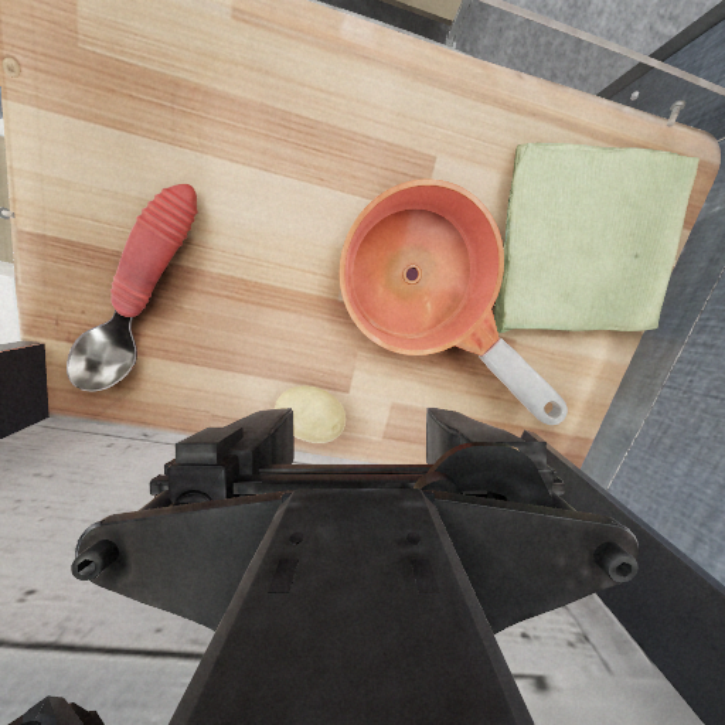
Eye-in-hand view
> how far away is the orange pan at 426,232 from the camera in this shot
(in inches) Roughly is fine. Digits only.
7
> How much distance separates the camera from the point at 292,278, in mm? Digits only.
170
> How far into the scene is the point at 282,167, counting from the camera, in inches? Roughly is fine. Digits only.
6
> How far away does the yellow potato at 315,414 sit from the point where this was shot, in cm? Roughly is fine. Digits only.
16
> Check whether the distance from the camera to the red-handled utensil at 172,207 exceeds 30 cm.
no
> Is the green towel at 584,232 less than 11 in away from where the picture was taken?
yes
